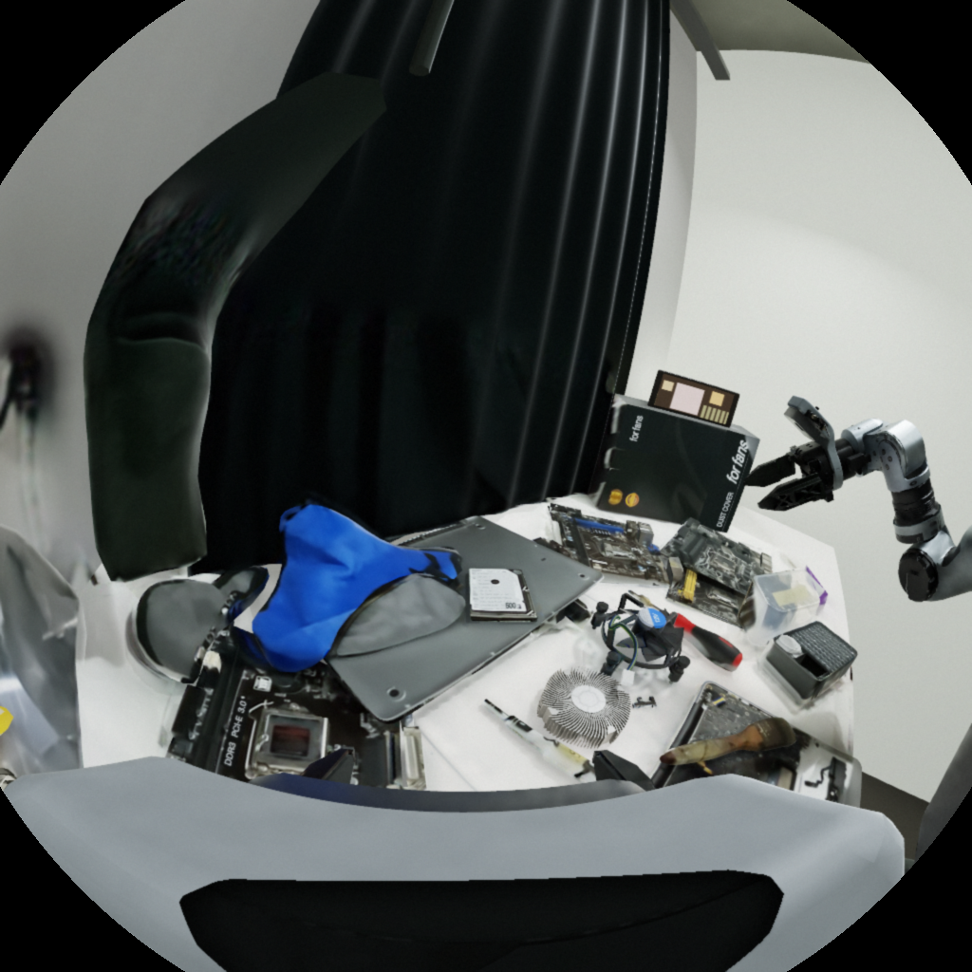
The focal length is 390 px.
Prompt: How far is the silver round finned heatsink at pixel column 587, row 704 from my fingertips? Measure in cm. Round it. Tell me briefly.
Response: approx 24 cm

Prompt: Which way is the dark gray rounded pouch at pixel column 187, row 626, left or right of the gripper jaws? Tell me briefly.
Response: The answer is left.

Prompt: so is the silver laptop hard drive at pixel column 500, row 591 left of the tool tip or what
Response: no

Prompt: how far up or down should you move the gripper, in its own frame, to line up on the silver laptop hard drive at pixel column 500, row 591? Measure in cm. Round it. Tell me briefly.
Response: Go 5 cm down.

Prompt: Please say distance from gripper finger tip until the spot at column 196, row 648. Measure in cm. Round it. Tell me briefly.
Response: roughly 30 cm

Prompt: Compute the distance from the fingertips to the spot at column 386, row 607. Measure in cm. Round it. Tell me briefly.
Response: Close to 28 cm.

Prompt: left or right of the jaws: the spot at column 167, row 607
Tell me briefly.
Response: From what I can see, left.

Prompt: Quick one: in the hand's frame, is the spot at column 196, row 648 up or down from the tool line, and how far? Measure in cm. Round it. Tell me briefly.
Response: The gripper should go 7 cm down.

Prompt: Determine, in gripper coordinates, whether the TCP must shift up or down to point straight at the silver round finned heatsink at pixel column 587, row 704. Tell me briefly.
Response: Go down.

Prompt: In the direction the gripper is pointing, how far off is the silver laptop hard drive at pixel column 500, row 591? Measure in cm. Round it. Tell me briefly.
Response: Close to 30 cm.

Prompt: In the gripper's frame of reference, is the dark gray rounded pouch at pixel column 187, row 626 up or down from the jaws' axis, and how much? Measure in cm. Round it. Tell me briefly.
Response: Go 5 cm down.

